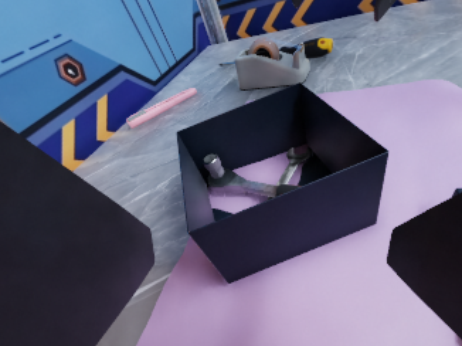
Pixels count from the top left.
Weighing the pink utility knife against the silver open-end wrench for camera distance, the nearer is the silver open-end wrench.
Relative to the camera, the dark blue box seen at (x=278, y=236) sits at a depth of 16.5cm.
The white tape dispenser is at a depth of 38.2cm.
Tip to tip, the white tape dispenser measures about 11.7cm.
